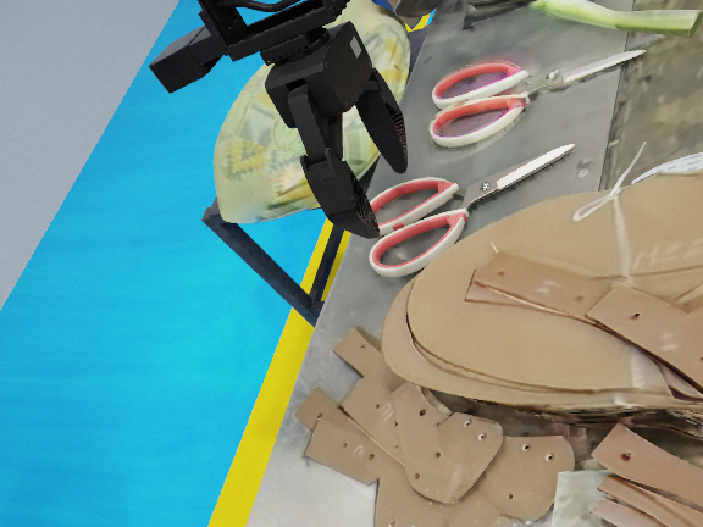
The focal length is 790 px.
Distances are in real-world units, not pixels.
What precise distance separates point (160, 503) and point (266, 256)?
648mm

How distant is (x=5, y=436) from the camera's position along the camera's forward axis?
2252 mm

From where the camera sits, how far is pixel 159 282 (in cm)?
233.4

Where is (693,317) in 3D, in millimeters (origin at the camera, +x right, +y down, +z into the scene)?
(210, 33, 484)

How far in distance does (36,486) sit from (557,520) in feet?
6.104

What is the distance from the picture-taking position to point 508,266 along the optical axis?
1.891 feet

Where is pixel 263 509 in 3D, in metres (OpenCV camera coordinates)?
(-0.072, 0.200, 0.648)

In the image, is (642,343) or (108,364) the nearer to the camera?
(642,343)

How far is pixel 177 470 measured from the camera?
1.813 metres

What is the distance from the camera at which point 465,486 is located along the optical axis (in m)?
0.559

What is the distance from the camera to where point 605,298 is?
0.519 meters

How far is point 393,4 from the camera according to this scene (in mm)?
1062

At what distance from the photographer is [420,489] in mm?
577

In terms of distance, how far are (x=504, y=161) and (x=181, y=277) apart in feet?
5.451

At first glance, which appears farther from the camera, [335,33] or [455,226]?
[455,226]

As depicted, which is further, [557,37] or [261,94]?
[261,94]

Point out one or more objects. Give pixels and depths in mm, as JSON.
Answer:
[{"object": "green stick", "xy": [659, 20], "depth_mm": 744}, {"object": "large shears", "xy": [519, 173], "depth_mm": 734}]

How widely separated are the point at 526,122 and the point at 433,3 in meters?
0.245
